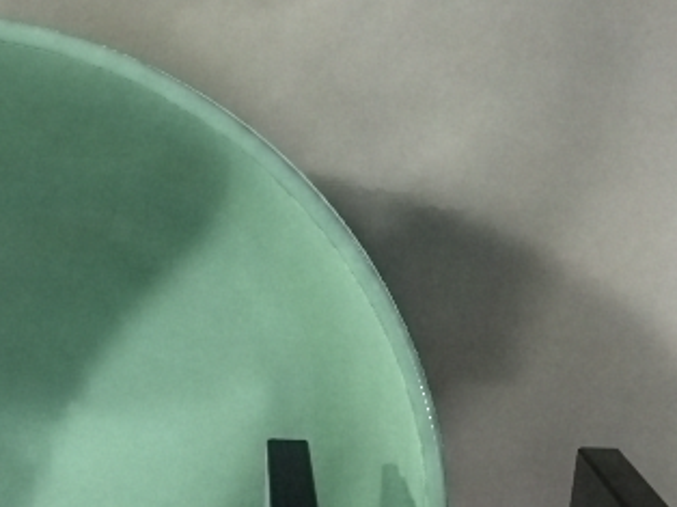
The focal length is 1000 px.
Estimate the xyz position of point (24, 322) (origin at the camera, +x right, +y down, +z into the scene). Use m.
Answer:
(-0.070, 0.015, 0.219)

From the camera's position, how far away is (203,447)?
0.724 ft

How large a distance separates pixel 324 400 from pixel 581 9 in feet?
0.30

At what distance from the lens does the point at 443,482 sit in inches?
5.73

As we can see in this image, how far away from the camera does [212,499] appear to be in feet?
0.72

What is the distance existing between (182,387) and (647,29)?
0.390 feet

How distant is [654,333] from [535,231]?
3.3cm

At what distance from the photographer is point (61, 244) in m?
0.21

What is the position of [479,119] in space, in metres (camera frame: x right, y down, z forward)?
(0.028, -0.026, 0.209)

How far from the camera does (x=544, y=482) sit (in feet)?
0.73

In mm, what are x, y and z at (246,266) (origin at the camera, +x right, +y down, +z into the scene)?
(-19, 3, 205)

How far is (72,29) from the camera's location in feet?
0.69

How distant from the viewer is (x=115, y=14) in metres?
0.21

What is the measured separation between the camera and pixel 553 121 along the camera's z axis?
20.8cm

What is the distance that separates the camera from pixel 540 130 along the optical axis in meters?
0.21

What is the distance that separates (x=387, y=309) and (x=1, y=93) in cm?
8.5
